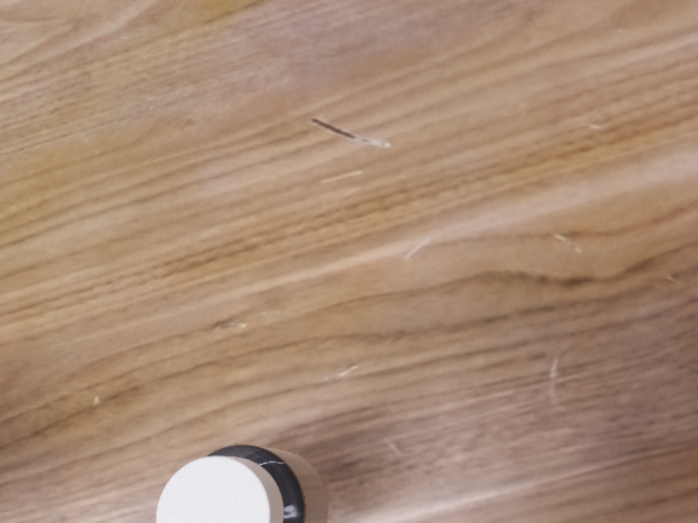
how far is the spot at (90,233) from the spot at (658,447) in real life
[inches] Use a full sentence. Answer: The distance from the spot at (658,447) to the spot at (90,233) is 10.2 in.
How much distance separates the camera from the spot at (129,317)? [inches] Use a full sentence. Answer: The distance between the camera and the spot at (129,317) comes out to 15.1 in.
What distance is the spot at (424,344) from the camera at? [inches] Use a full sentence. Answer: As far as I can tell, the spot at (424,344) is 14.2 in from the camera.
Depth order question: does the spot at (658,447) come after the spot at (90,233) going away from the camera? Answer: Nope.
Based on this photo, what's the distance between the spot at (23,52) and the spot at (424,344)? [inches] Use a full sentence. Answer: The distance separating the spot at (23,52) and the spot at (424,344) is roughly 9.4 in.
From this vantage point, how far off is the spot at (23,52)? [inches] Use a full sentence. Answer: The camera sees the spot at (23,52) at a depth of 16.7 in.
